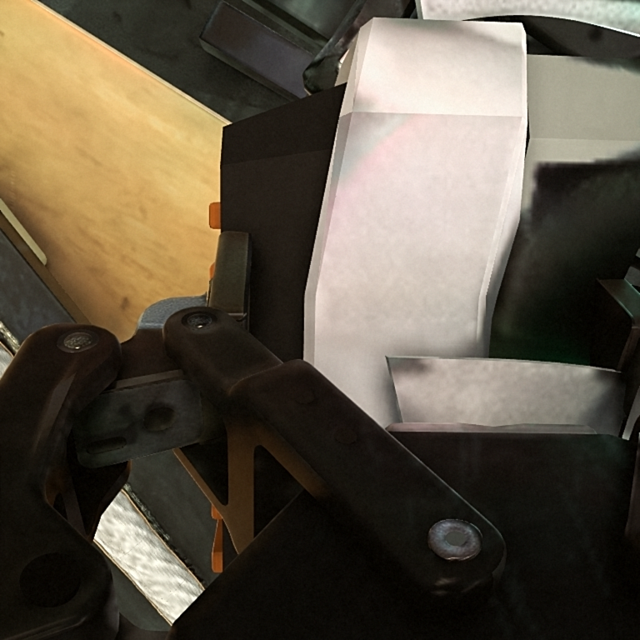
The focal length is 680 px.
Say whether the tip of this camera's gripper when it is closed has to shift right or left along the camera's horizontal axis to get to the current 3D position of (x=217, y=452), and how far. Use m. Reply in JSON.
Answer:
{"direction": "left", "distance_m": 0.036}

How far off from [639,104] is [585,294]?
1.64 inches

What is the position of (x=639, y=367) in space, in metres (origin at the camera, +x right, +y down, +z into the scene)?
(0.059, 0.009, 0.125)

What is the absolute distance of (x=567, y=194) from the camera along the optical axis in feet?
0.442

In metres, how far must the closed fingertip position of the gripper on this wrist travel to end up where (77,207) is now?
0.187

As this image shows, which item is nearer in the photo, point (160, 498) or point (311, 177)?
point (311, 177)

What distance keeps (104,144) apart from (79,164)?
0.046 ft

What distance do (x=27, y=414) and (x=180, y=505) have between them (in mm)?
186

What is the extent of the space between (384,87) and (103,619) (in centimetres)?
10.2

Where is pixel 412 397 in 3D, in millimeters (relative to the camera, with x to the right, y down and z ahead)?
(17, 14, 123)

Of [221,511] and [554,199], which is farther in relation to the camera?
[554,199]

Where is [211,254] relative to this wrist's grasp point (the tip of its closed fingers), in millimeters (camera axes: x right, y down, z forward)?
(-67, -15, 142)

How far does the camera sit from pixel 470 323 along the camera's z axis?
0.133 m

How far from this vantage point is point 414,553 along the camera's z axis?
2.64 inches

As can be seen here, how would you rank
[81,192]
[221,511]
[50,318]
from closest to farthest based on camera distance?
1. [221,511]
2. [50,318]
3. [81,192]

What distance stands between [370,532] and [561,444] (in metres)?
0.035

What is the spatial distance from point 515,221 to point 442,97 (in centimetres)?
2.8

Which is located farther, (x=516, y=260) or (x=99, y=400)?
(x=516, y=260)

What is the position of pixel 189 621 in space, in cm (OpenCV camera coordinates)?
(-1.3, 3.0, 6.8)

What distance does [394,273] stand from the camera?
13.0 cm

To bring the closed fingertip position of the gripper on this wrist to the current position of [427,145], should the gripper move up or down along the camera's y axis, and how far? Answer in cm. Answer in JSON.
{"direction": "up", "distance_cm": 1.8}

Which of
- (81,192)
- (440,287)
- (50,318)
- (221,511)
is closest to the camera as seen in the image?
(221,511)

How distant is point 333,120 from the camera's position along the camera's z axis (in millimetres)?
144

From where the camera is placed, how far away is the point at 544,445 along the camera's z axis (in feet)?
0.302

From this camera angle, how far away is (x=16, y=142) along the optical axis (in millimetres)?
295

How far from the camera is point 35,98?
292 mm

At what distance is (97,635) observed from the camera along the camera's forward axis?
66 millimetres
